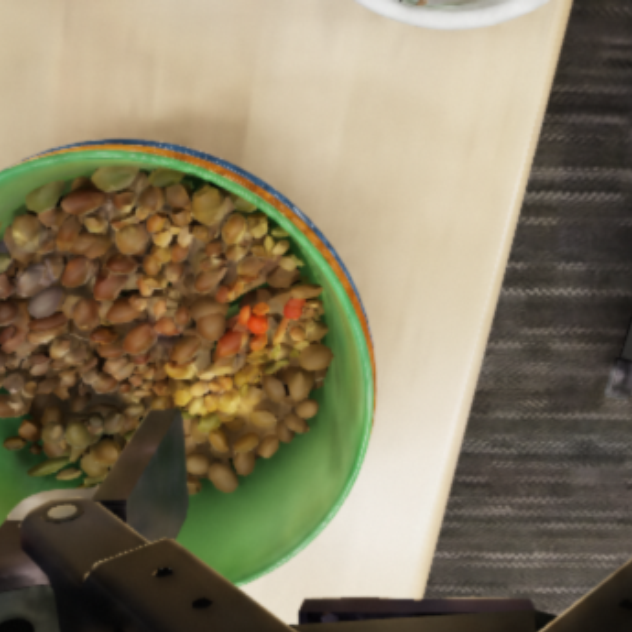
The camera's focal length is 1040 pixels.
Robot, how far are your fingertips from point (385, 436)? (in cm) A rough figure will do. 12 cm
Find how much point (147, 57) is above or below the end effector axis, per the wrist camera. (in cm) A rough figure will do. 6 cm up
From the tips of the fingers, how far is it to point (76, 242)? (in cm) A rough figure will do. 11 cm
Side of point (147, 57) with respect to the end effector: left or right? left
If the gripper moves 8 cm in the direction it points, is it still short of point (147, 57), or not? yes
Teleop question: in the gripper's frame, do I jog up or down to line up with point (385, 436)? down
